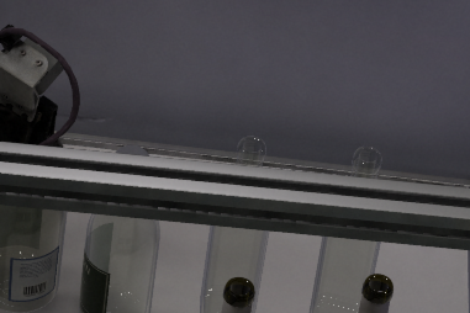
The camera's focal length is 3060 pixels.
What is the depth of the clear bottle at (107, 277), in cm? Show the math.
Actual span ≈ 7.6 cm
Opposite edges: (81, 275), (154, 282)
Apparent span = √((154 − 81)² + (282 − 275)²) = 73 px
Distance = focal length × actual span ÷ apparent span = 3060 × 7.6 ÷ 73 = 318.6 cm
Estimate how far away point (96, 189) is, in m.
1.98
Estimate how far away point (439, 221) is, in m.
2.00
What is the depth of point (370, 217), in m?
2.00
